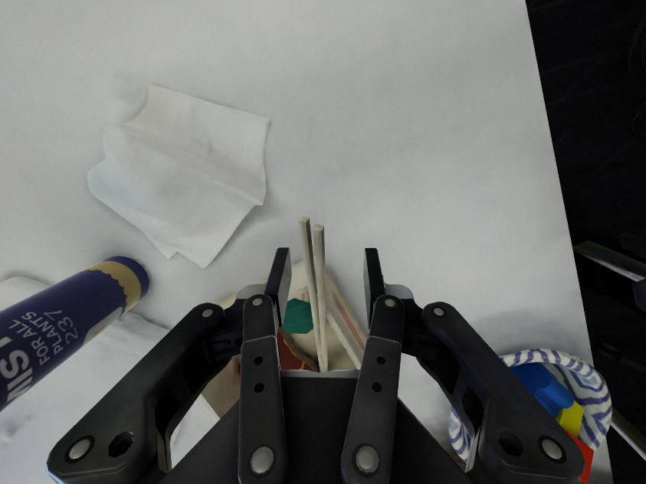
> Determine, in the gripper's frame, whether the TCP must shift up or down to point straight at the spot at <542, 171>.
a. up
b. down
a. up
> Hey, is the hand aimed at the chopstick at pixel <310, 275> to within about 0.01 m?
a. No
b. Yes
a. No
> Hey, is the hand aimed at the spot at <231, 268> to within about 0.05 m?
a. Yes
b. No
b. No
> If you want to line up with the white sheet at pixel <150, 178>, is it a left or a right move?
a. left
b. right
a. left
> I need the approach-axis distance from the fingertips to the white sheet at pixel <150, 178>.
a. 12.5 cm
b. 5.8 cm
b. 5.8 cm
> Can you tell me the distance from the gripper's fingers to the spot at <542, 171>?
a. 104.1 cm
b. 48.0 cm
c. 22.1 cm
c. 22.1 cm
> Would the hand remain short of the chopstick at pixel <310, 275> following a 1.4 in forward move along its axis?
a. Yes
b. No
b. No
